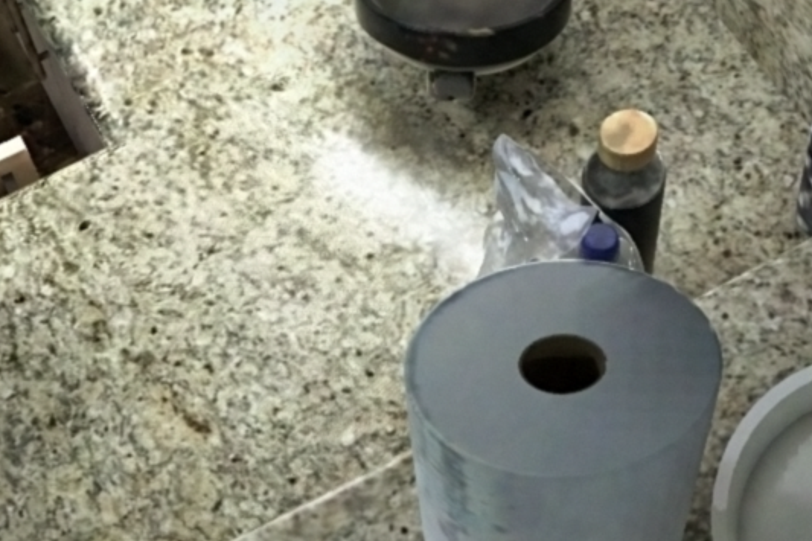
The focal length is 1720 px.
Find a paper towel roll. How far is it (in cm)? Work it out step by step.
Position in the image: (537, 375)
Edge pixels: (411, 441), (706, 441)
Apparent span = 706 - 411 = 295 px
Physical span ~ 18.3 cm
Distance = focal length * physical span / apparent span = 1720 * 18.3 / 295 = 106.7 cm
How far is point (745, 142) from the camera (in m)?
1.607
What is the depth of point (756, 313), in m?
1.383
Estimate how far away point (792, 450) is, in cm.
131.1
